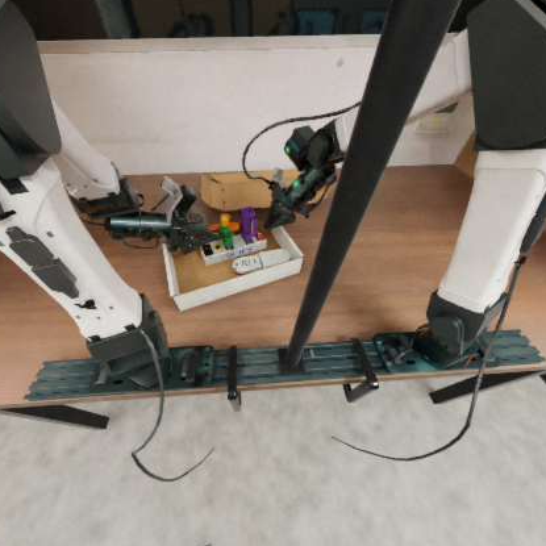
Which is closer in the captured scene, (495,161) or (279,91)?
(495,161)

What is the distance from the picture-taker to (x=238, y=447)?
3.036 feet

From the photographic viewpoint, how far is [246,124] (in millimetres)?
763

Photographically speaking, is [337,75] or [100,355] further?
[337,75]

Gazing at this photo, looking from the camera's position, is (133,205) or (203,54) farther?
(203,54)

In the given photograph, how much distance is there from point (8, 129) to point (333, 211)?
0.666 ft

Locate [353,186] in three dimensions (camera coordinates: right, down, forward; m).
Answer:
(0.045, -0.052, 0.129)

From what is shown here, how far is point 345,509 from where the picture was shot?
33.47 inches

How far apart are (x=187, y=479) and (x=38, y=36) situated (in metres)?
1.547

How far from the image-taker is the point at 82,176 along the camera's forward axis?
0.840 feet

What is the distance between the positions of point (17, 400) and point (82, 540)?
81.4cm

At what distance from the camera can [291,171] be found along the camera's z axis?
87.1cm

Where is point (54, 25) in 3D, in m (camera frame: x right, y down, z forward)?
(-0.628, -0.711, 0.543)

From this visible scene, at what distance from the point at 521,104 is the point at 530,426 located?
4.828 ft

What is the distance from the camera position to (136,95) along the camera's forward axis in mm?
651

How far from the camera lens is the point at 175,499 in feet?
2.684

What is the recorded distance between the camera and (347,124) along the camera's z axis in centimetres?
34.4

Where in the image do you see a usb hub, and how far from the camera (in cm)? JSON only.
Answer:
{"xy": [219, 253], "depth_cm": 54.6}
